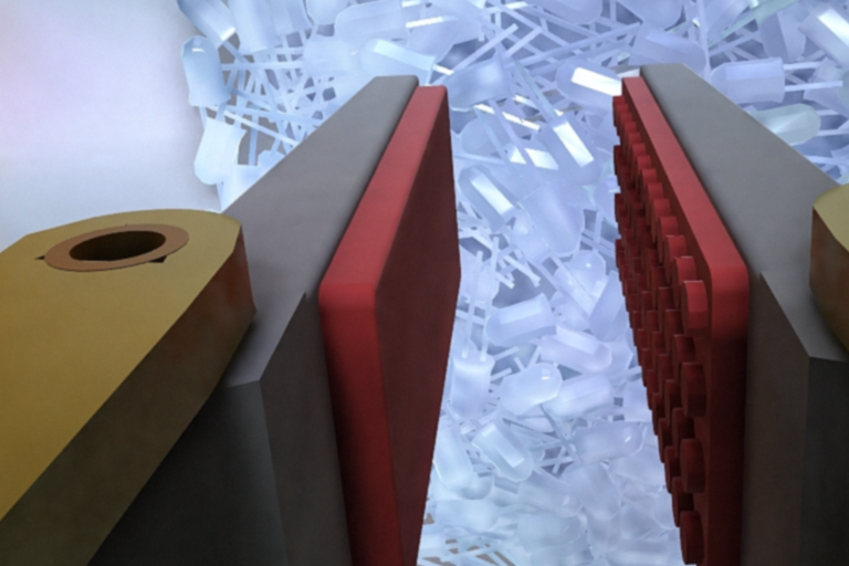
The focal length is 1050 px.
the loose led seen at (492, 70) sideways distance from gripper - 0.005 m left.
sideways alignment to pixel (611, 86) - 0.009 m right.
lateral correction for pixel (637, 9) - Right.
